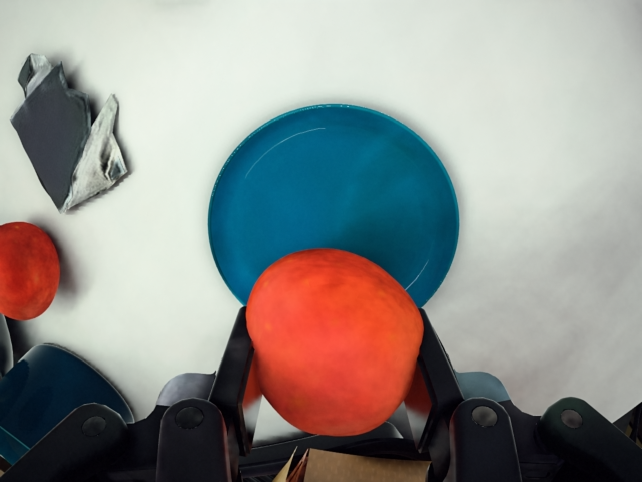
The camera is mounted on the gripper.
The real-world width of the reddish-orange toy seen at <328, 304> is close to four centimetres.
